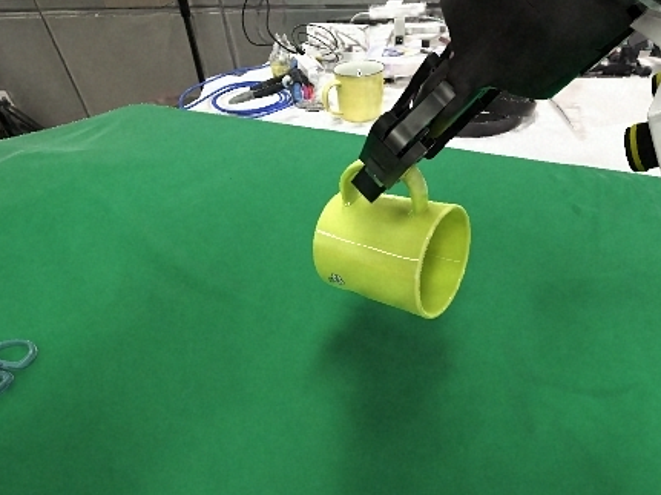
**For a two-finger grasp, how wide is the yellow mug at (353, 106) (m)? Leave out the unit.**
0.111

**Identify the one closer to the camera: the yellow cup at (401, 238) or the yellow mug at (353, 106).**
yellow cup

